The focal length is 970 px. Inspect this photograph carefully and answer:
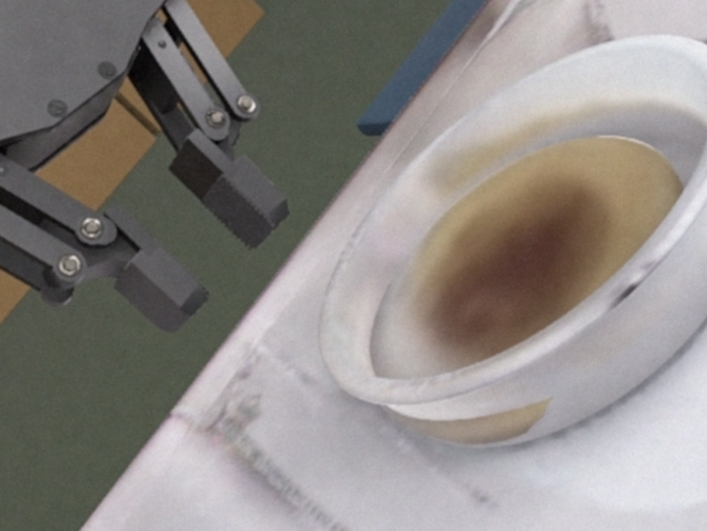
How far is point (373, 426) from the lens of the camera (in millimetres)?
281

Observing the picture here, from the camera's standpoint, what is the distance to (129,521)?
13.42 inches

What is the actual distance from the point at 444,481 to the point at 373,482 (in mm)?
26

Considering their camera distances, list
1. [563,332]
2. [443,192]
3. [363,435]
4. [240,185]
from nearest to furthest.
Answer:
[563,332] → [240,185] → [363,435] → [443,192]

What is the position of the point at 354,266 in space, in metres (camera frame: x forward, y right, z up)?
(0.295, 0.000, 0.000)

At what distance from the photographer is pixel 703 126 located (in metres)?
0.249

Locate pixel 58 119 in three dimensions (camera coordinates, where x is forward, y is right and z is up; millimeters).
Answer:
(217, -67, 33)

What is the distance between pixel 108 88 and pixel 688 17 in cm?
18.7

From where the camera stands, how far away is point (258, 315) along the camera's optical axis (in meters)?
0.380

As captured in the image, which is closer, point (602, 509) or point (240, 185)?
point (602, 509)

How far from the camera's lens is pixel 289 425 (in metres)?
0.312

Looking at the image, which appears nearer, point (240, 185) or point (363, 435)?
point (240, 185)

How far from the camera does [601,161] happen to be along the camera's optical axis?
0.263 metres

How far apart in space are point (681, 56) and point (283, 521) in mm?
165

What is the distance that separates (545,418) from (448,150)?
0.108m

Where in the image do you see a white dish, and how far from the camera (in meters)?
(655,307), 0.211 meters

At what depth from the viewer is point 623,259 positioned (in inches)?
9.06

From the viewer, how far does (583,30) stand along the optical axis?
35.6 cm
